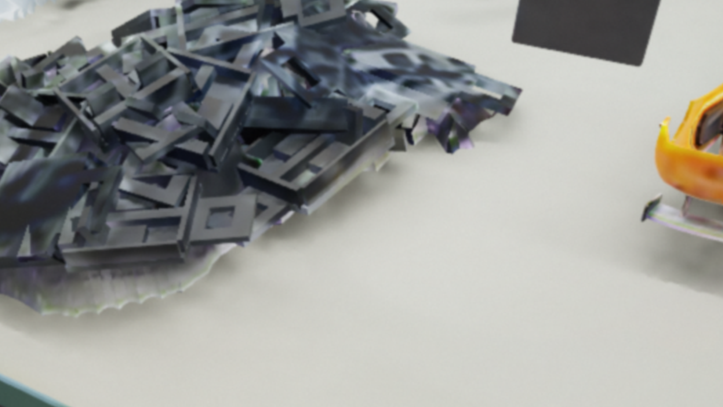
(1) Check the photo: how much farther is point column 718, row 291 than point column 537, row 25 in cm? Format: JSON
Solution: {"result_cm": 22.6}
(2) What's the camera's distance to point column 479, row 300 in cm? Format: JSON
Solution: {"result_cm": 46.0}
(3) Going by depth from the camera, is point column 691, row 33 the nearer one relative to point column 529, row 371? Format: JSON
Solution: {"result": false}
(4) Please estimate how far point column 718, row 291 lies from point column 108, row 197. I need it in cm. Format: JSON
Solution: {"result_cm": 22.2}
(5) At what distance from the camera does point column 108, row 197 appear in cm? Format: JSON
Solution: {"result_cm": 45.5}
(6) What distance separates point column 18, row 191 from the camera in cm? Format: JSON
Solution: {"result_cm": 48.8}
